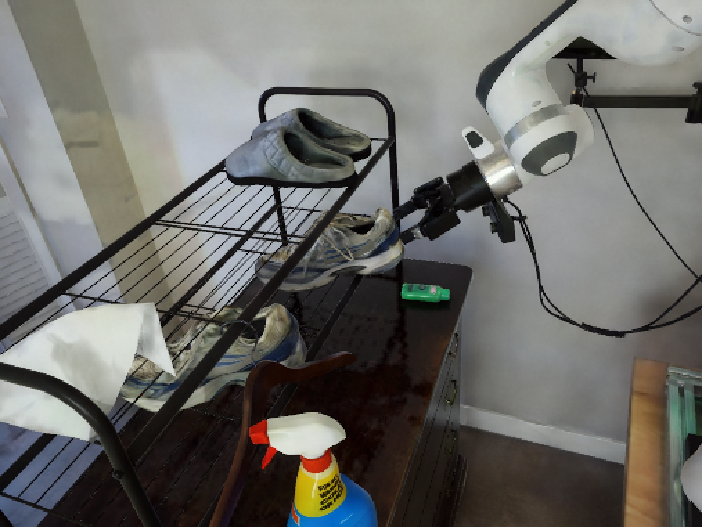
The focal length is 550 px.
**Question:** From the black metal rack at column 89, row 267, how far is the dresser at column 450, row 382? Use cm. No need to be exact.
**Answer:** Approx. 81 centimeters

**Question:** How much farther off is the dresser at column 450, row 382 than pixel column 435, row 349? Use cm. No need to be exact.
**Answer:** Approx. 22 centimeters

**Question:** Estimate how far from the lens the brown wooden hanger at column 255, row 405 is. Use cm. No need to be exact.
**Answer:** Approx. 67 centimeters

